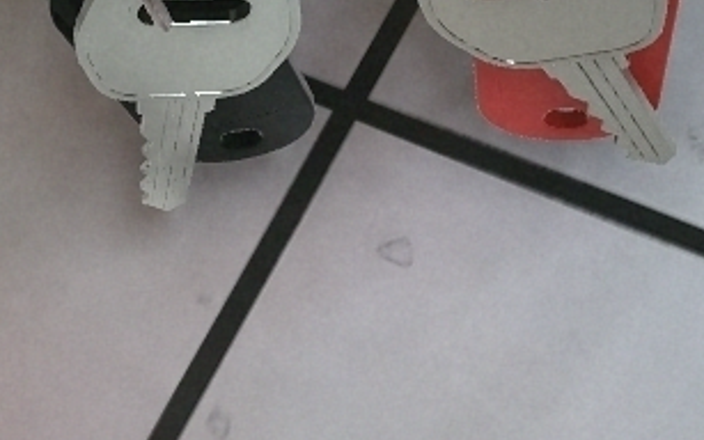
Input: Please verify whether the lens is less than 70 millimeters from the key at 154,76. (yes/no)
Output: No
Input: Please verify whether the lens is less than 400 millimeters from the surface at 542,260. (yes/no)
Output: Yes
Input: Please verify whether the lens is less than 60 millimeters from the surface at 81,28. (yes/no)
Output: No
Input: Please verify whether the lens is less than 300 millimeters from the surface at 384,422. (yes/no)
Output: Yes
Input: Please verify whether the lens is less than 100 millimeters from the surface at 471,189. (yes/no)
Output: No
